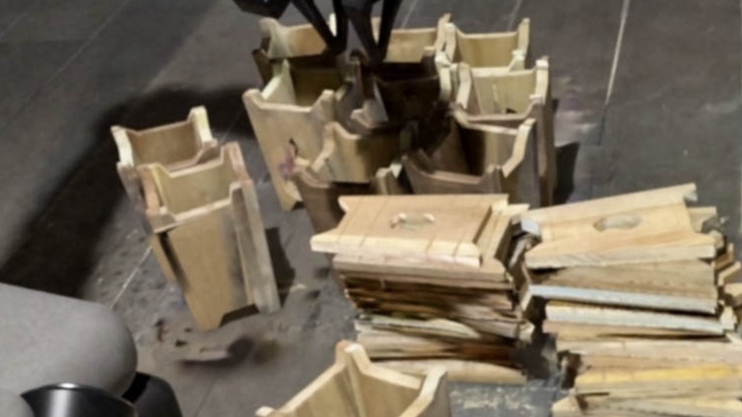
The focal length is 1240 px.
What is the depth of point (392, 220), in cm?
110.5
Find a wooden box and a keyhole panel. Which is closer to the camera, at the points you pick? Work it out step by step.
Wooden box: pixel (232, 250), depth ≈ 122.3 cm
Keyhole panel: pixel (583, 227), depth ≈ 106.5 cm
Depths: 106.5 < 122.3
Closer: keyhole panel
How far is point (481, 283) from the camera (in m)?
1.060
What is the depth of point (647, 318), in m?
1.053
